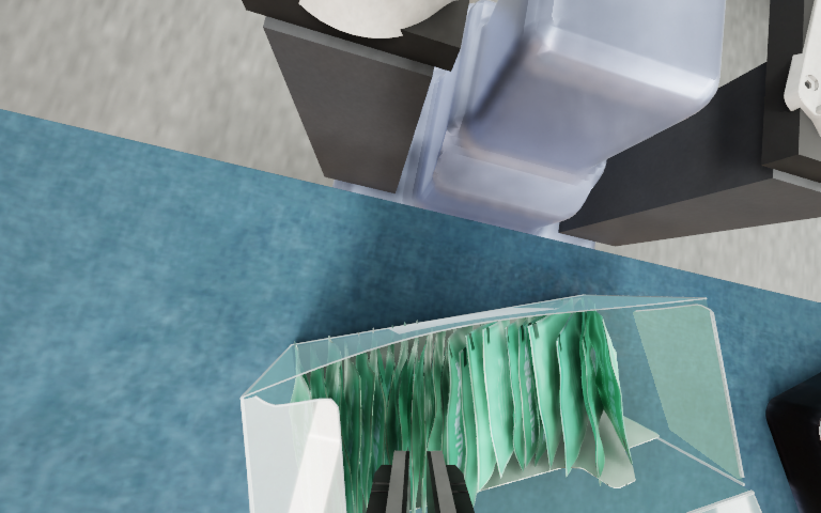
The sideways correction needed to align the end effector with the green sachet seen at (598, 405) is 14 cm right.
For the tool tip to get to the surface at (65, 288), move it 23 cm left, 8 cm up and 7 cm forward.
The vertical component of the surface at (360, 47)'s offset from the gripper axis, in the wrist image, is 27 cm up.
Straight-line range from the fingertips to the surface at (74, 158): 30 cm.
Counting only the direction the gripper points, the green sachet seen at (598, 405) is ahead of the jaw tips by 10 cm.
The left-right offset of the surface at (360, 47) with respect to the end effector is 4 cm left.
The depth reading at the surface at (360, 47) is 24 cm.
